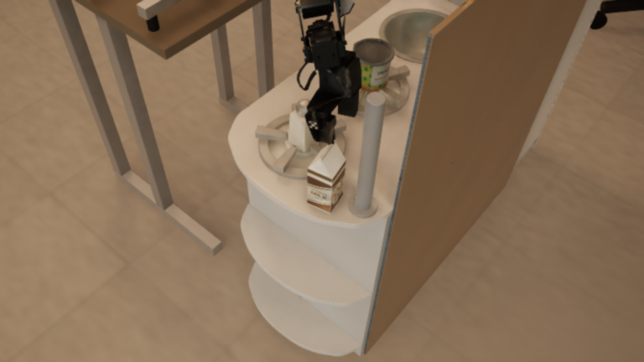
please estimate depth for the point at [374, 178]
About 750 mm.
Distance of the point at [164, 25] from the lens?
914 mm from the camera.
What's the 3D distance the point at [299, 169] to the point at [63, 31]?
Roughly 603 mm in a straight line.
Give the depth of the point at [423, 24] relative to the camera.
1117 mm.
If I'm looking through this camera, how far away is the point at [438, 29]?
Its depth is about 581 mm.
Work out how far the point at [464, 187] is from the camera's viewpoint.
Close to 1085 mm.
From the camera, how far is the point at [63, 31]?
The point at [63, 31] sits about 1113 mm away.
What distance separates the point at [299, 169] from the camera?
839 mm from the camera.
